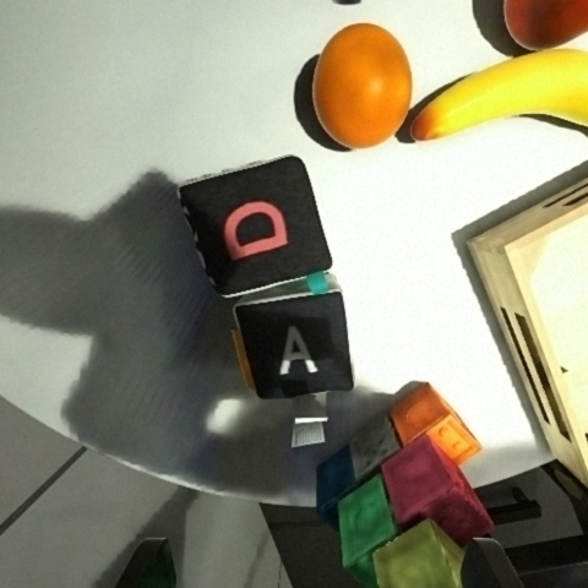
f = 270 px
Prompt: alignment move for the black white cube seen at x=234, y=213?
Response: Left: 5.2 centimetres; up: 9.8 centimetres.

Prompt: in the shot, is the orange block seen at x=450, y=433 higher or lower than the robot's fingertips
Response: Higher.

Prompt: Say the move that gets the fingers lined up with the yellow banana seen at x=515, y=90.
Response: Right: 13.7 centimetres; up: 18.1 centimetres.

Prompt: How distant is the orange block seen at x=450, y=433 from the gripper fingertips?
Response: 20.3 centimetres.

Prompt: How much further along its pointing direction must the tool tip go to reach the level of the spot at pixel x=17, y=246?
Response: 18.1 centimetres.

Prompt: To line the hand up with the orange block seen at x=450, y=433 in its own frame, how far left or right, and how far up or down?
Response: Right: 12.0 centimetres; down: 9.5 centimetres.

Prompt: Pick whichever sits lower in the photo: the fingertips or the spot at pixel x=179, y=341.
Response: The fingertips.

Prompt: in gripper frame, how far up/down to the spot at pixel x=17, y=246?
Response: Up: 6.9 centimetres.

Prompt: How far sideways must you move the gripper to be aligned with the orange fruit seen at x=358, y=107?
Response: Right: 2.4 centimetres.

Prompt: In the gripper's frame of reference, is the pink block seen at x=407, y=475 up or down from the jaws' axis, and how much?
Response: Down: 11.0 centimetres.

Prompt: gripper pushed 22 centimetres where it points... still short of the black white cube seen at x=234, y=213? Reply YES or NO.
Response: NO.

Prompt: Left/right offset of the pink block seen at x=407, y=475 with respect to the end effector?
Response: Right: 7.3 centimetres.

